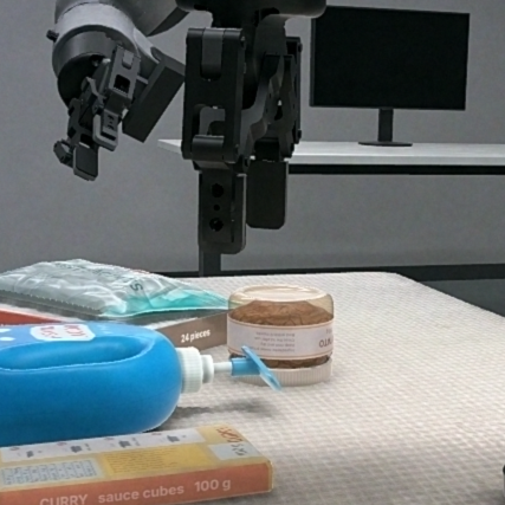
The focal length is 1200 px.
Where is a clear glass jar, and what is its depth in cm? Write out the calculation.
Position in the image: (285, 319)
Edge pixels: (227, 327), (333, 327)
Size in the image = 333 - 227 = 106 px
Physical size ≈ 8.2 cm
Depth = focal length * physical size / size in the image = 1200 * 8.2 / 106 = 92.8 cm
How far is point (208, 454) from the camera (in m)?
0.687
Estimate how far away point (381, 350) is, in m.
1.054
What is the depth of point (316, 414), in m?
0.847
